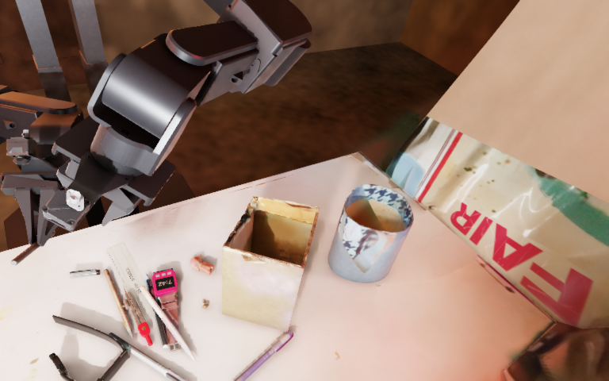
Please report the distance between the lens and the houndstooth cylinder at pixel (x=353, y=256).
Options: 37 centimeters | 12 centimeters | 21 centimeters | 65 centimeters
65 centimeters
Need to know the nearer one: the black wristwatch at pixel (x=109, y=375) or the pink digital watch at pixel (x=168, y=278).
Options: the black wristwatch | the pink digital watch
the black wristwatch
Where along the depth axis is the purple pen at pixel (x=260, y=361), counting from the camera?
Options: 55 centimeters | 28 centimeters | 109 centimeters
55 centimeters
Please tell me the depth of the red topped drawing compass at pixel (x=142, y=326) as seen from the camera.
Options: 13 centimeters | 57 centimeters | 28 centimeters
57 centimeters
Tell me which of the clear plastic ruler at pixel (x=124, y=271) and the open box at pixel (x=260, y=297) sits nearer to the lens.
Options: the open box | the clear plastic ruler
the open box
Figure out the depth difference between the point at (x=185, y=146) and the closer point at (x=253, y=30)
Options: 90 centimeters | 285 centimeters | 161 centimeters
161 centimeters
